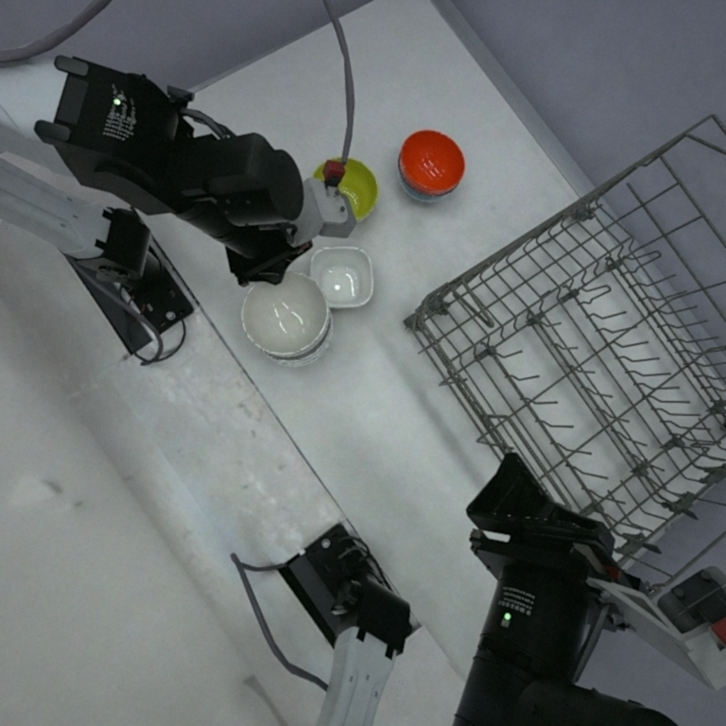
Depth estimate for the red bowl at (430, 149), please. (Unit: cm) Answer in a sentence.
The red bowl at (430, 149) sits 68.8 cm from the camera.
I'd like the distance from the camera to the white round bowl at (282, 327). (Unit: cm) Answer in a sentence.
The distance between the lens and the white round bowl at (282, 327) is 57.6 cm.
depth check: the surface at (247, 268) beyond the white square bowl at (343, 264)? (yes/no)
no
Can you tell how far the grey dish rack at (577, 215) is from the camera in cm? Answer in a sentence.
The distance between the lens and the grey dish rack at (577, 215) is 70.7 cm.
Is the surface at (431, 393) more distant from the camera than 40 cm? (yes/no)
yes
Looking at this photo, would you say the surface at (331, 149) is nearer to the camera than the surface at (98, 509)? (yes/no)
no
Is it more than 130 cm from the camera to the surface at (64, 440)? (yes/no)
no
